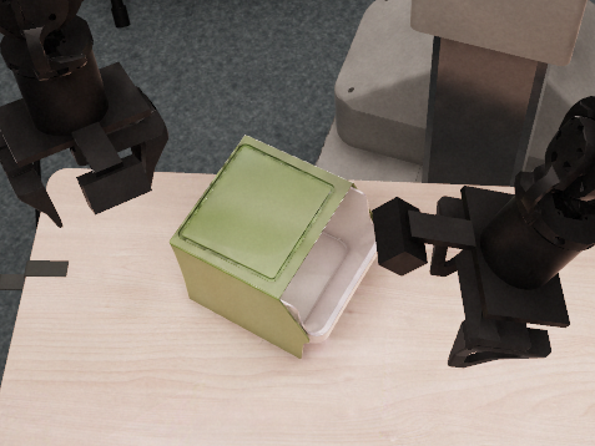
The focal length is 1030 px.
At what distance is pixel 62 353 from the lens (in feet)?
3.494

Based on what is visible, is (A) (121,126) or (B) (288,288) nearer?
(A) (121,126)

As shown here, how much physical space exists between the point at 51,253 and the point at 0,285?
0.238ft

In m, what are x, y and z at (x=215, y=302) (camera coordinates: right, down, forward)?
(-0.083, 0.080, 1.047)

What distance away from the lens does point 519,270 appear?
673mm

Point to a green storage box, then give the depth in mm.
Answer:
(272, 275), 951 mm

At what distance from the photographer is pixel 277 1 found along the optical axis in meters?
2.070

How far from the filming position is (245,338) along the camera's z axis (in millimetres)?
1060

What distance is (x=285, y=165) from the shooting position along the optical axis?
101.1 cm

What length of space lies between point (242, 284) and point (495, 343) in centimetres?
33.1

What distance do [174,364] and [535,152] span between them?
0.652 meters

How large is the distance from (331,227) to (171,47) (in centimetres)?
104.6

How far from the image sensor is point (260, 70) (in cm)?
199.0

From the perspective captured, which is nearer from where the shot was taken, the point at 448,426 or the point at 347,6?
the point at 448,426

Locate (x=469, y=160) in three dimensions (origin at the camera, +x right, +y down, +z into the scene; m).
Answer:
(0.208, -0.076, 1.237)

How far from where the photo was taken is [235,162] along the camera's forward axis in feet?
3.325

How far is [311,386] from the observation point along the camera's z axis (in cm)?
103.0

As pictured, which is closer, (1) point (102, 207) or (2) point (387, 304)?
(1) point (102, 207)
